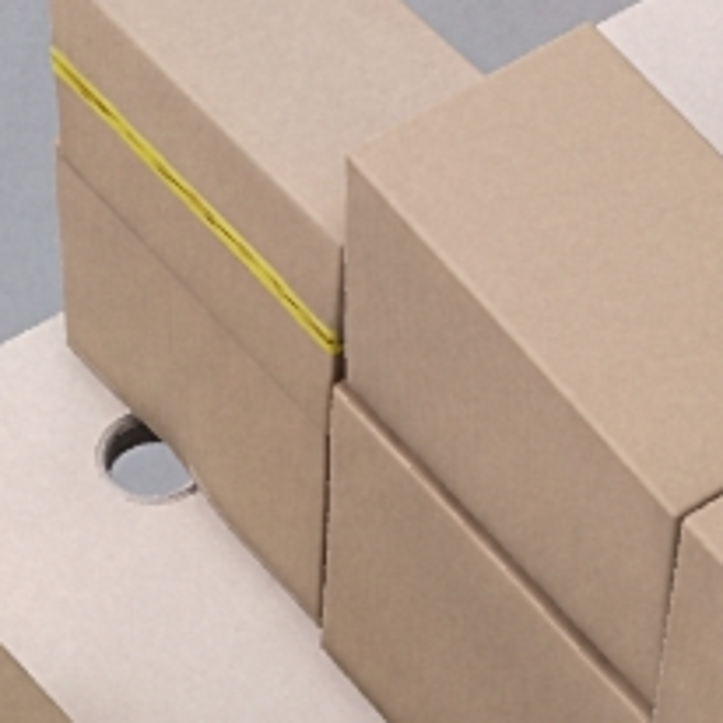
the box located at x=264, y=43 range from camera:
2.1 meters.
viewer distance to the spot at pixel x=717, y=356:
1.9 meters.
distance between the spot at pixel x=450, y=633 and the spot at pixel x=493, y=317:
0.3 meters.
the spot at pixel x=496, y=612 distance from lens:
2.1 meters.
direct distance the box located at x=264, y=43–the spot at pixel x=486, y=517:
0.3 meters.
